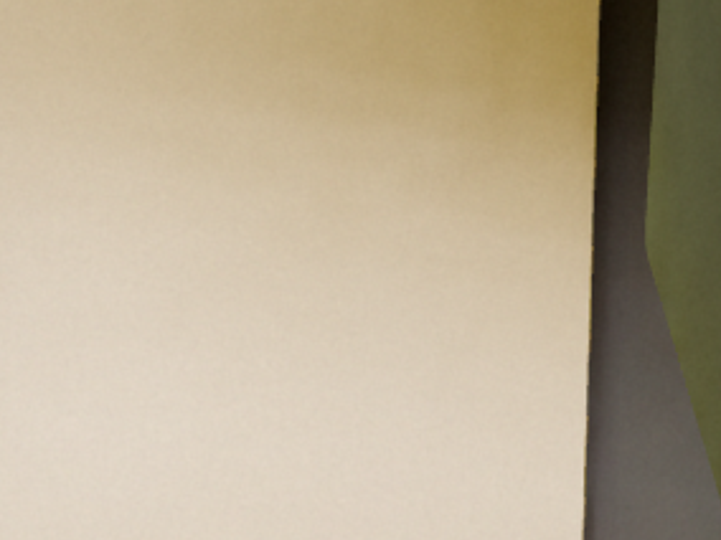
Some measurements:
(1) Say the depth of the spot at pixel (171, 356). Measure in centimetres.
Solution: about 16.5 centimetres
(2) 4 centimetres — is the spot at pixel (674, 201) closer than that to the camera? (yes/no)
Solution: no
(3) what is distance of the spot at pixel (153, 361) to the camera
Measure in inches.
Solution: about 6.5 inches
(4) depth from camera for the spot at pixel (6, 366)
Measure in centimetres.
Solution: about 17.1 centimetres
